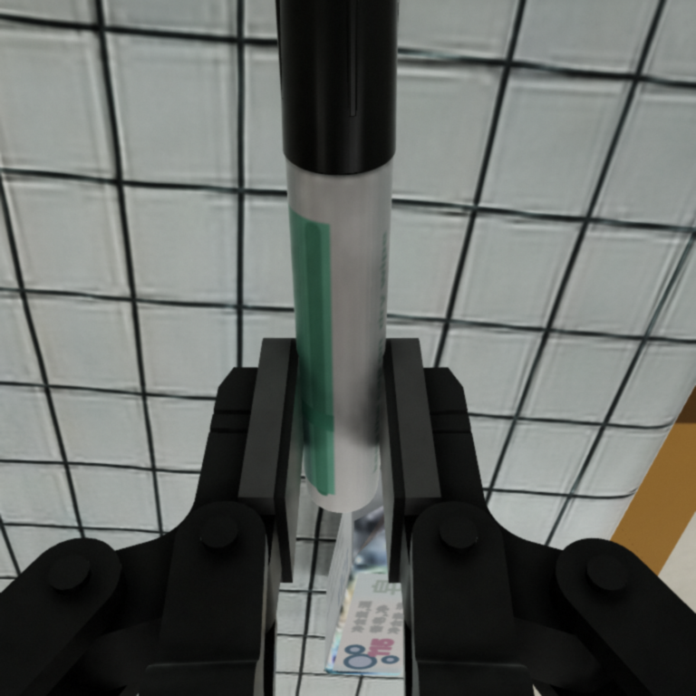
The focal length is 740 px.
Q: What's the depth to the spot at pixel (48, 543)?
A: About 0.359 meters
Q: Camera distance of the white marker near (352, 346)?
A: About 0.119 meters
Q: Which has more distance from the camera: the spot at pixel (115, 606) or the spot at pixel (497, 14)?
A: The spot at pixel (497, 14)
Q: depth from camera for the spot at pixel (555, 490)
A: About 0.333 meters
